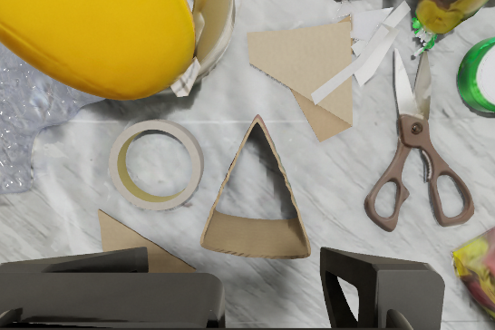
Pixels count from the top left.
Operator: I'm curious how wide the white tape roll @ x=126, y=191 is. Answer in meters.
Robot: Maybe 0.097 m.
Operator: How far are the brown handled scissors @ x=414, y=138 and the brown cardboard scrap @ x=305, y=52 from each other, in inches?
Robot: Around 5.8 in.
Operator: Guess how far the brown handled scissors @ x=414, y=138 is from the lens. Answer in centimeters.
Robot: Estimated at 36.0 cm.
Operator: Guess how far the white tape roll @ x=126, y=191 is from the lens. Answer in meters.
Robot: It's roughly 0.352 m from the lens.
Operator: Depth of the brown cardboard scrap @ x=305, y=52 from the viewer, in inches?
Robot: Estimated at 13.6 in.
